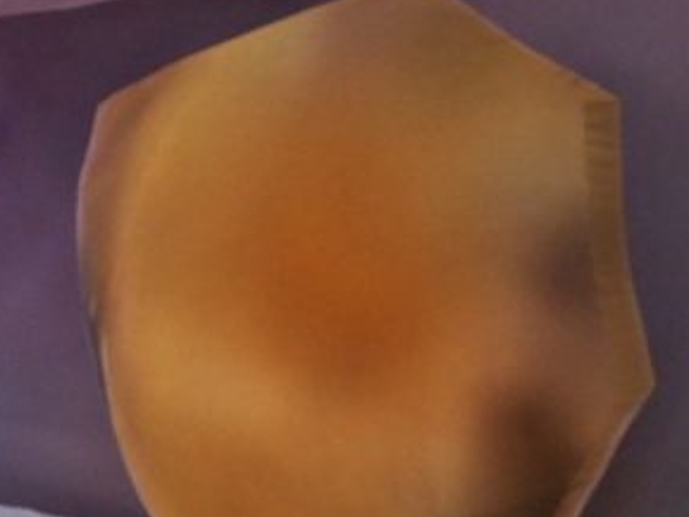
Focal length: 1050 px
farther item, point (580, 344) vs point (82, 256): Point (82, 256).
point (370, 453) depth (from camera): 16.2cm.
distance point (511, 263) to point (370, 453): 3.6cm.
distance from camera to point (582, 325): 15.7cm.
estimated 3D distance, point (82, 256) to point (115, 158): 2.5cm.
